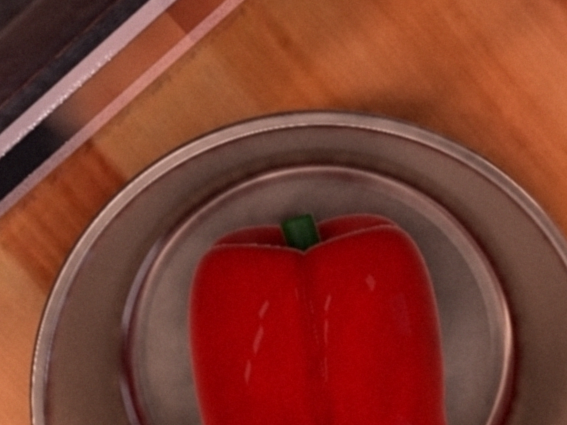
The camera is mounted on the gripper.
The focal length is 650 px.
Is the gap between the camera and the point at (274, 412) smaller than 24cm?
Yes
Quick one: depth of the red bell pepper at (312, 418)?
9.9cm
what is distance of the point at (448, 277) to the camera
14.0cm
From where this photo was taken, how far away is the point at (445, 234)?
13.9cm
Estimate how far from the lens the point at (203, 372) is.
10.6cm
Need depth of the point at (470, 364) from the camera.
14.1cm
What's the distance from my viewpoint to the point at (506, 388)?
14.0cm
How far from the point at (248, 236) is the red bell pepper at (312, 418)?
3.8cm
